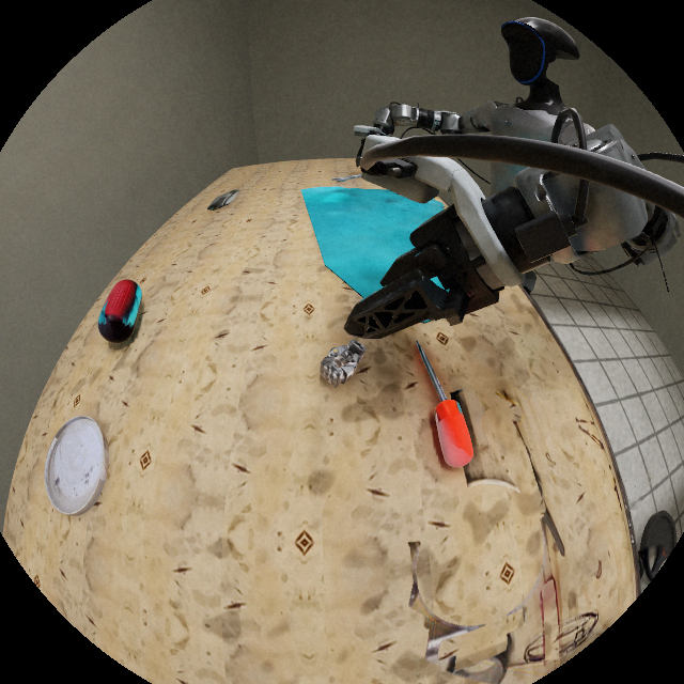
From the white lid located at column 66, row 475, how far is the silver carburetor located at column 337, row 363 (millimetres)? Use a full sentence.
The actual distance between the white lid located at column 66, row 475 and the silver carburetor located at column 337, row 363 is close to 301 mm.
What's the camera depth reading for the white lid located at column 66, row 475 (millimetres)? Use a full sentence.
Seen from the camera, the white lid located at column 66, row 475 lies at a depth of 142 mm.
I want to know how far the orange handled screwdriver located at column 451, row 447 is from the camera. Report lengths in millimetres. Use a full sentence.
The camera is separated from the orange handled screwdriver located at column 451, row 447 by 171 mm.
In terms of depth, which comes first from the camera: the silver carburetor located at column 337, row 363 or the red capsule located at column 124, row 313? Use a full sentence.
Looking at the silver carburetor located at column 337, row 363 and the red capsule located at column 124, row 313, what sits nearer the lens is the silver carburetor.
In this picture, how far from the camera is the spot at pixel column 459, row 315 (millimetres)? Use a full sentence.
The distance from the camera to the spot at pixel column 459, row 315 is 128 mm.
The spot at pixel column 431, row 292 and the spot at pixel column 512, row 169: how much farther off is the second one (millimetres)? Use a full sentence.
Along the optical axis, the spot at pixel column 512, row 169 is offset behind the spot at pixel column 431, row 292 by 211 mm.
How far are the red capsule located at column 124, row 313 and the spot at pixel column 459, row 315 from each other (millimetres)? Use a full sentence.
The actual distance between the red capsule located at column 124, row 313 and the spot at pixel column 459, row 315 is close to 335 mm.
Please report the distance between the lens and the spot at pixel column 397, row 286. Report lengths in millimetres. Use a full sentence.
The spot at pixel column 397, row 286 is at a depth of 146 mm.
